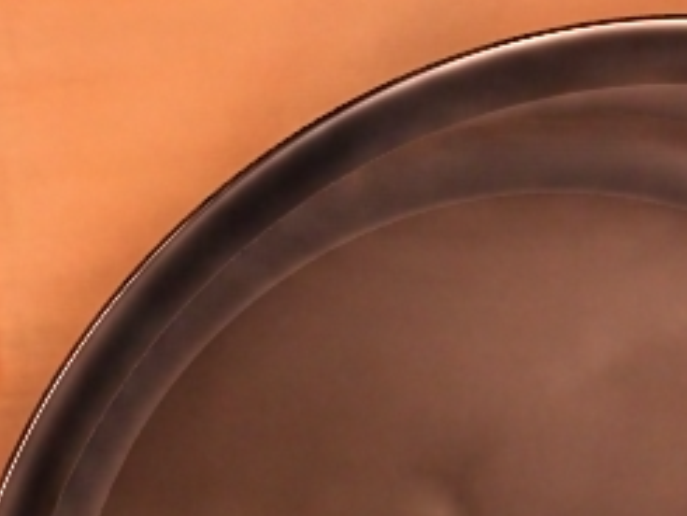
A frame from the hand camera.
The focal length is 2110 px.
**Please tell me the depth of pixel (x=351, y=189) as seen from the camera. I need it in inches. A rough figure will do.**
6

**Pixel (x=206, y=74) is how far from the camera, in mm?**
165

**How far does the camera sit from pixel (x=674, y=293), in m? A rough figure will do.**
0.17

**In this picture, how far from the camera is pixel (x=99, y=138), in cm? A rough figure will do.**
16

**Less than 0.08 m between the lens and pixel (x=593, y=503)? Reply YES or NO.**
NO.

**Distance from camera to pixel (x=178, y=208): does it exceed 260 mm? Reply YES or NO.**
NO.

